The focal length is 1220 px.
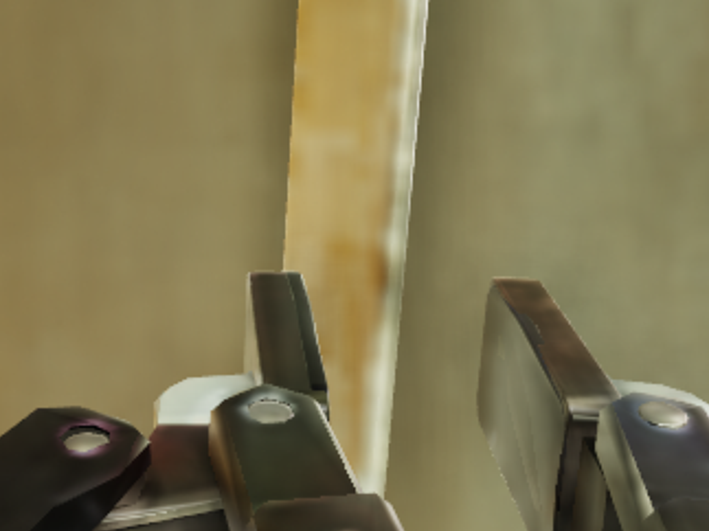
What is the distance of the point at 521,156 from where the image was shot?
19.3 cm

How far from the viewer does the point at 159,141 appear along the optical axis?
23.9 cm

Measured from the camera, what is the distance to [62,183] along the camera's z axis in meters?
0.260

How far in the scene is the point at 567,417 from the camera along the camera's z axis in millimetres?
137

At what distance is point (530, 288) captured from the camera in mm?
166

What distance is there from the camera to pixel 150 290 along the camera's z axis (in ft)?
0.826

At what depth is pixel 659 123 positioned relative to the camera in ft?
0.588
